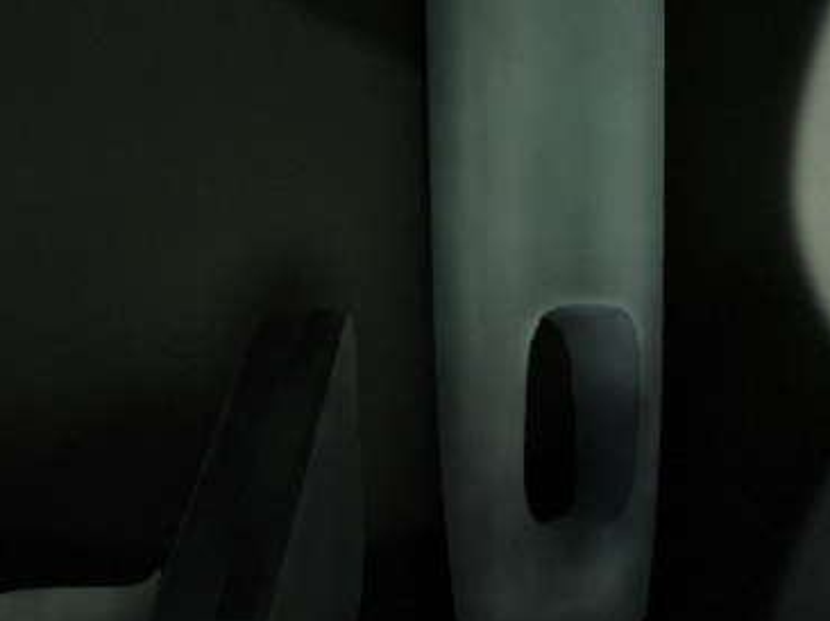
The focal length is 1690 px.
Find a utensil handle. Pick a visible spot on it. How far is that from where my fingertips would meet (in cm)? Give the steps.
Where the fingertips would meet: at (643, 430), depth ≈ 11.6 cm
Utensil handle: at (586, 69), depth ≈ 16.1 cm
Ahead = object depth − fingertip depth = 16.1 − 11.6 = 4.5 cm
Right of the fingertips ≈ -0.3 cm
Down from the fingertips ≈ -2.8 cm
Straight-line distance = √(ahead² + right² + down²) = √(4.5² + (-0.3)² + (-2.8)²) = 5.3 cm
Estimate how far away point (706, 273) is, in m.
0.17
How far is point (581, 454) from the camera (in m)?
0.17
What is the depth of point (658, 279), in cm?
16.4
